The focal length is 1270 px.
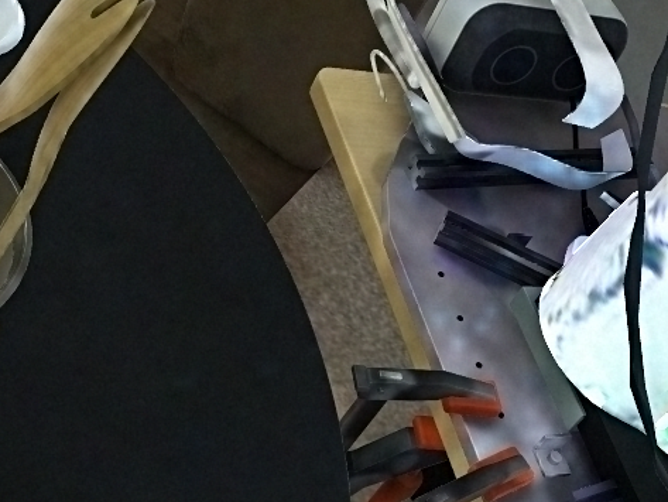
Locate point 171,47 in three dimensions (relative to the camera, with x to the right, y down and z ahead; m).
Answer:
(-0.277, -0.347, 2.168)

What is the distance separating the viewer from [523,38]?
40.21 inches

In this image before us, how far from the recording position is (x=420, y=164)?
3.166 ft

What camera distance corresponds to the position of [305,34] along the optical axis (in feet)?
6.30

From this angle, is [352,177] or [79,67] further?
[352,177]

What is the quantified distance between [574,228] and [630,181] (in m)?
0.11

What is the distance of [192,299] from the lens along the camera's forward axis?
2.603 feet

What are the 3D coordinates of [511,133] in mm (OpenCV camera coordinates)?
(150, -99, 1067)

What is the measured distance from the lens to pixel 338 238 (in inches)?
79.45

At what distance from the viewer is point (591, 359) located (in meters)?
0.84

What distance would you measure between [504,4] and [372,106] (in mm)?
134

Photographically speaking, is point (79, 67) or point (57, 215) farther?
point (57, 215)

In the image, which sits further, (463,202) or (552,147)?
(552,147)

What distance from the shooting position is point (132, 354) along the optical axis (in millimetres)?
747

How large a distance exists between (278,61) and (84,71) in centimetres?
148.9

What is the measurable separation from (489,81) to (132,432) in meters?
0.48

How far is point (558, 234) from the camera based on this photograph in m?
1.00
